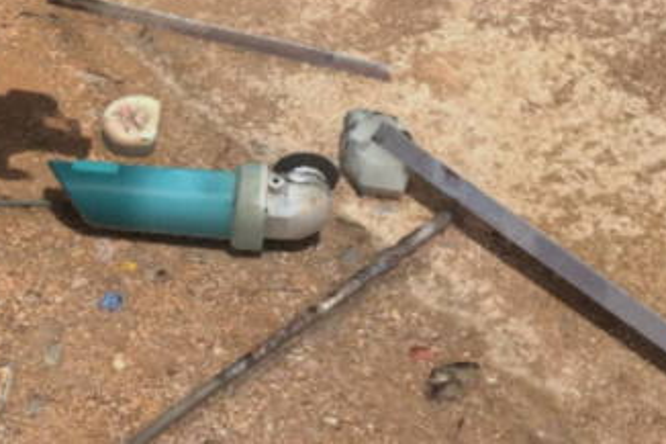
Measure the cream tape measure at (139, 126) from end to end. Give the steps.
Actual size ≈ 6.2 cm
Endpoints: (102, 126), (159, 126)
Size in pixels = 159 - 102 = 57 px
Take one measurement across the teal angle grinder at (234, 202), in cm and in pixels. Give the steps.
Actual size ≈ 26.1 cm
Endpoints: (76, 208), (330, 199)
Size in pixels = sqrt((330 - 76)^2 + (208 - 199)^2) = 254 px
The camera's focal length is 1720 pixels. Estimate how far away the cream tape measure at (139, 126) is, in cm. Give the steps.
Distance = focal length * actual size / size in pixels = 1720 * 6.2 / 57 = 187.1 cm
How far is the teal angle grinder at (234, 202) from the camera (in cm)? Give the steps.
Distance = focal length * actual size / size in pixels = 1720 * 26.1 / 254 = 176.7 cm
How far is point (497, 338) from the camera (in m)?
1.73
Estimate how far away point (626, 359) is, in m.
1.72
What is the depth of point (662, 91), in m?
2.02
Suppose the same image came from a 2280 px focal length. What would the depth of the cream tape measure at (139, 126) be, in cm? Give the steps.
Distance = focal length * actual size / size in pixels = 2280 * 6.2 / 57 = 248.0 cm
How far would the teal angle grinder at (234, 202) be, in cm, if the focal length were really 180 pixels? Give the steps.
Distance = focal length * actual size / size in pixels = 180 * 26.1 / 254 = 18.5 cm
